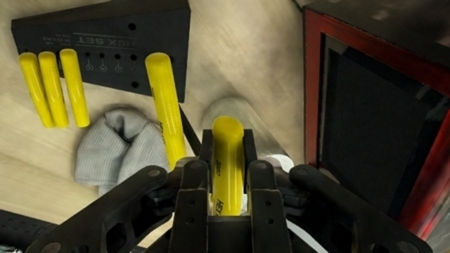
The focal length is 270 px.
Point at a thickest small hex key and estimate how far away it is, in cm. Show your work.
Pixel: (79, 102)
Edge pixels: (67, 49), (83, 127)
Size in pixels = sqrt((83 - 67)**2 + (127 - 49)**2) = 80 px
True size ~ 7.8 cm
Depth = focal length * true size / size in pixels = 270 * 7.8 / 80 = 26.3 cm
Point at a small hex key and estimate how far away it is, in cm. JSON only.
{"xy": [54, 99], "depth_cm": 24.7}
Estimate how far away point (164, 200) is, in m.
0.13
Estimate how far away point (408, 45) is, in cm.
26.2
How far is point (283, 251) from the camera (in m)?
0.08
